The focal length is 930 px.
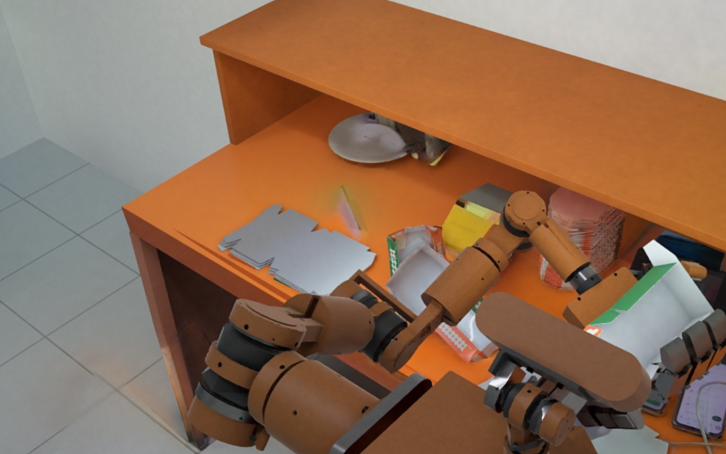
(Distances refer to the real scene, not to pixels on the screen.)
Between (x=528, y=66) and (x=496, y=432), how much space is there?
3.931 ft

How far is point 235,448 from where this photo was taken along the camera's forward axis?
270.9cm

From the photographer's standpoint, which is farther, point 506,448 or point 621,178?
point 621,178

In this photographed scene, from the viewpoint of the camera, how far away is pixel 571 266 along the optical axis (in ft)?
4.578

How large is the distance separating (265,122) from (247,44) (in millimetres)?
333

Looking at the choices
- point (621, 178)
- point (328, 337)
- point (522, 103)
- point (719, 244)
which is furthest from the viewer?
point (522, 103)

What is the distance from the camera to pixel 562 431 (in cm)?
76.6

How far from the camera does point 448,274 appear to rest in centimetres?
142.9

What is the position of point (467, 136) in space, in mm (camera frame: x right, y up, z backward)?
(197, 172, -1763)

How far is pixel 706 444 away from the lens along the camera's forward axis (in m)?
1.527

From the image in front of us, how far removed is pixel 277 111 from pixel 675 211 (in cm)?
122.4

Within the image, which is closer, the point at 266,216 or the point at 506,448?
the point at 506,448

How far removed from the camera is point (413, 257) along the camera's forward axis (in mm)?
1790

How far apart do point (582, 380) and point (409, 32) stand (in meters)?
1.490

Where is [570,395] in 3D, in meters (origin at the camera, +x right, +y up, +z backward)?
(0.243, -0.197, -1.091)

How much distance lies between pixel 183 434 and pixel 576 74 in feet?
5.220

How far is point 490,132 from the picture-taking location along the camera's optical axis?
176.7 centimetres

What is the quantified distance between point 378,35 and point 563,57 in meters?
0.428

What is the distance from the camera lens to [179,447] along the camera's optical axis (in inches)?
107.34

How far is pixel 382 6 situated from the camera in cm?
225.6

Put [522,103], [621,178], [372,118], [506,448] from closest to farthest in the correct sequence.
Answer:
[506,448]
[621,178]
[522,103]
[372,118]

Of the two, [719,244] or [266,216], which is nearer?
[719,244]

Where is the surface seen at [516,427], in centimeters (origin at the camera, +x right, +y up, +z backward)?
(13.0, -16.9, -78.5)
